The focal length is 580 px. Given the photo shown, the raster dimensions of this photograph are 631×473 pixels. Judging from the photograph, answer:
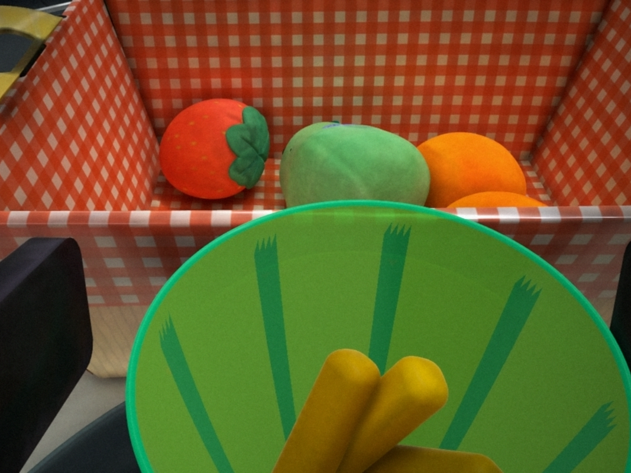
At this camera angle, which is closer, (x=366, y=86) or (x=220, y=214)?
(x=220, y=214)

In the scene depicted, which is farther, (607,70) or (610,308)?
(607,70)

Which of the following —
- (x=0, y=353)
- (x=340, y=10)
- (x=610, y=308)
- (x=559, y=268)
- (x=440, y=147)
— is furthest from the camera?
(x=340, y=10)

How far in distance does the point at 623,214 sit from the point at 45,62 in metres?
0.20

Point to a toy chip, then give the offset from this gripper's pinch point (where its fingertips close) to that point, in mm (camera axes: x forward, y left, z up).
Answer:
(382,428), offset (25, -10, -38)

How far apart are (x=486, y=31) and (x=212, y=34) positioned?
0.14 meters

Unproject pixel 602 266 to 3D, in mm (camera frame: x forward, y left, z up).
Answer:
(170, -83, -9)

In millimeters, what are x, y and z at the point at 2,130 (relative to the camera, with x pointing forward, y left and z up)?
(184, 100, 34)

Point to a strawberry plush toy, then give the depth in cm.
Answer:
[213, 142], 27.0 cm

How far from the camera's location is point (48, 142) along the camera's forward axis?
0.685ft

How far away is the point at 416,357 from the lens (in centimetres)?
13.2

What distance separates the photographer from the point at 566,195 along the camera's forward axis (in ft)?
0.96

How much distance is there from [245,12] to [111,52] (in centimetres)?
6.7

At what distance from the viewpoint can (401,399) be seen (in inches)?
5.02

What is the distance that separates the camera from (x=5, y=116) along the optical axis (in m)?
0.19

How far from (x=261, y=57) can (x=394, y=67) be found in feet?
0.23

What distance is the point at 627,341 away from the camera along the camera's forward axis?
92mm

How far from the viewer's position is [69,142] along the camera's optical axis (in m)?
0.22

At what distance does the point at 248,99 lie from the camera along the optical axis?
30.7 cm
